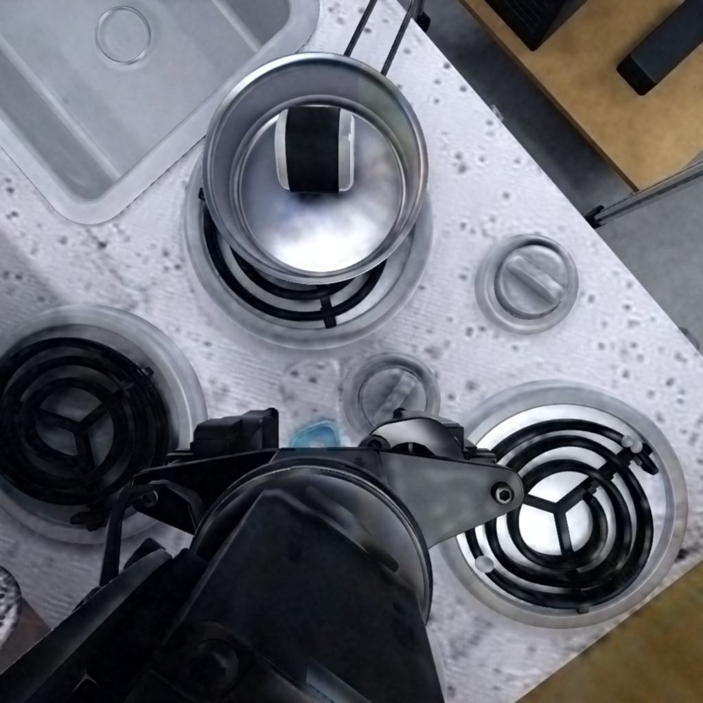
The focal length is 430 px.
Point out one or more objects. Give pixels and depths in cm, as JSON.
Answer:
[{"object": "silver metal pot", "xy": [249, 202], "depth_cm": 21.1}, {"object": "stove knob", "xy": [537, 282], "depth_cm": 20.6}]

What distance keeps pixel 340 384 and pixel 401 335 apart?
4.3 centimetres

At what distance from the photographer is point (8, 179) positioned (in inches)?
9.32

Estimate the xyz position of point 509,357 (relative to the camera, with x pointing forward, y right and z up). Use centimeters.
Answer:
(23.1, 8.6, -0.3)

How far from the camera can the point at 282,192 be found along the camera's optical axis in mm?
210

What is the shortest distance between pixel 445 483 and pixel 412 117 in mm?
149

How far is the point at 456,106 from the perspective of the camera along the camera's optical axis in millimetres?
225

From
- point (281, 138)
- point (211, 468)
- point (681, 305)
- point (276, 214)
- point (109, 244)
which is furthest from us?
point (681, 305)

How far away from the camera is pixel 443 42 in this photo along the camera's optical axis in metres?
0.809

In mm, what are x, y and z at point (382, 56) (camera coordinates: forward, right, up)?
(225, 17, 156)

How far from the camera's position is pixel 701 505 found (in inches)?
9.13

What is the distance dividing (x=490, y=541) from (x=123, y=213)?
0.866 ft

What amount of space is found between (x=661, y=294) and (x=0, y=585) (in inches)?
39.64

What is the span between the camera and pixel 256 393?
9.38 inches

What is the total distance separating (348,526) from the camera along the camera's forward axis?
67 millimetres

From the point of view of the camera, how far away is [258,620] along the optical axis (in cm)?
3.7

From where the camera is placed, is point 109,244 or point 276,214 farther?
point 109,244

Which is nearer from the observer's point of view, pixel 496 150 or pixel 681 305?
pixel 496 150
